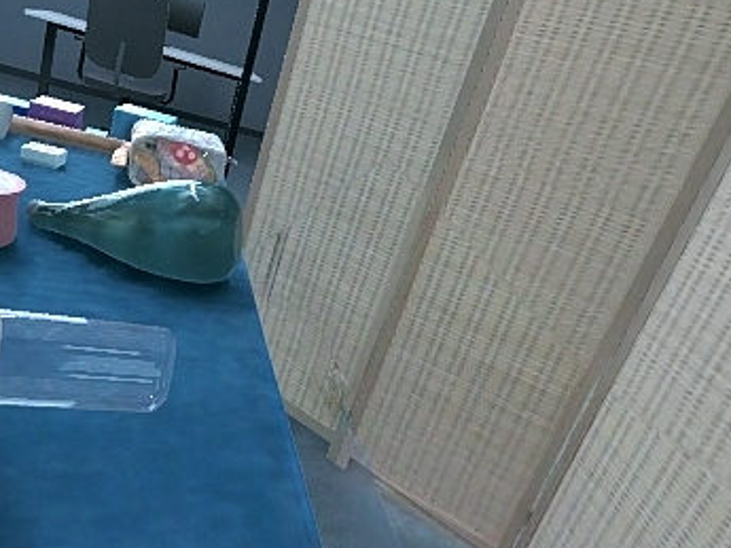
**Question:** 20 centimetres — is the dark green glass bottle at (179, 235) closer than that to the camera?
1) Yes 2) No
**Answer:** 2

**Question:** 100 centimetres — is the brown wooden stick at (64, 134) closer than that to the camera?
1) No 2) Yes
**Answer:** 2

**Question:** 20 centimetres — is the clear plastic bottle at (30, 350) closer than that to the camera?
1) No 2) Yes
**Answer:** 1

**Question:** 280 centimetres — is the surface at (541, 384) closer than that to the camera?
1) Yes 2) No
**Answer:** 1

